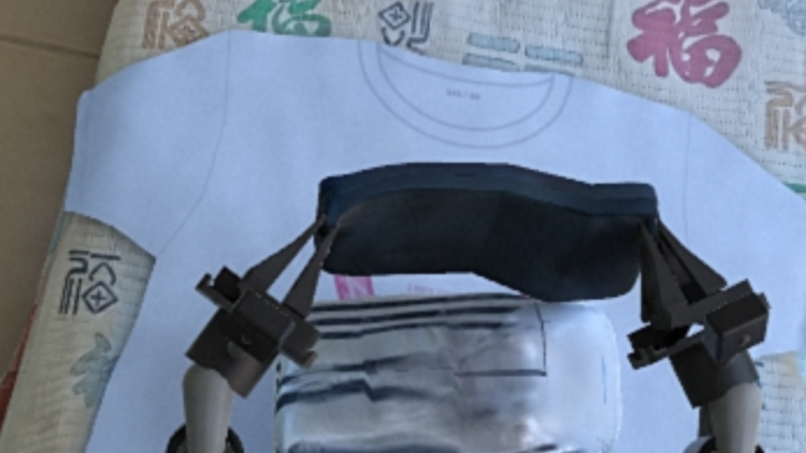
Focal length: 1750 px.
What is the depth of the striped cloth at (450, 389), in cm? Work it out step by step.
Real size ≈ 30.0 cm
Endpoints: (274, 389), (620, 389)
Size in pixels = 620 − 274 = 346 px
Distance = focal length × real size / size in pixels = 1750 × 30.0 / 346 = 151.7 cm
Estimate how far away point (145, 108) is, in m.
1.658
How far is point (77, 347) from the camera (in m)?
1.598
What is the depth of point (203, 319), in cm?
160.8
